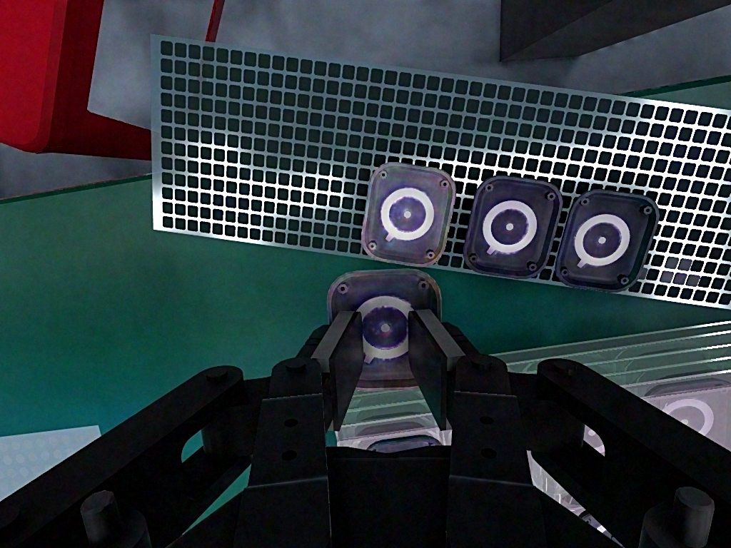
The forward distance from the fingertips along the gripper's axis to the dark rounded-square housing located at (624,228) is 6 cm.
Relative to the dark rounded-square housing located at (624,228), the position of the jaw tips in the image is lower.
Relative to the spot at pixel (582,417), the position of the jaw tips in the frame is higher.
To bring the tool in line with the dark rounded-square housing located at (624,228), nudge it right.
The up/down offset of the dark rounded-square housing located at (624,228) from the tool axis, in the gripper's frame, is 3 cm up.
